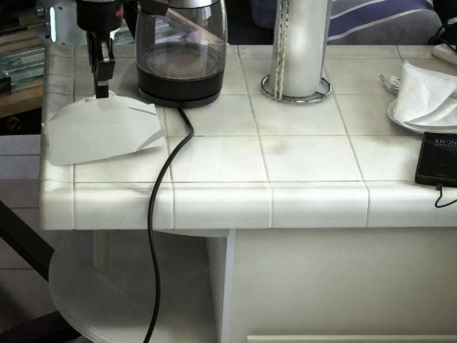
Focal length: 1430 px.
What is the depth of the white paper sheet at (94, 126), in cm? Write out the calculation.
Physical size ≈ 17.9 cm
Edges: (48, 137), (156, 113)
Size in pixels = √((156 − 48)² + (137 − 113)²) = 111 px
Depth = focal length × physical size ÷ size in pixels = 1430 × 17.9 ÷ 111 = 230.6 cm
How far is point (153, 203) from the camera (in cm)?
219.1
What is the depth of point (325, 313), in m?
2.343
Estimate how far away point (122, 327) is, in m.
2.446
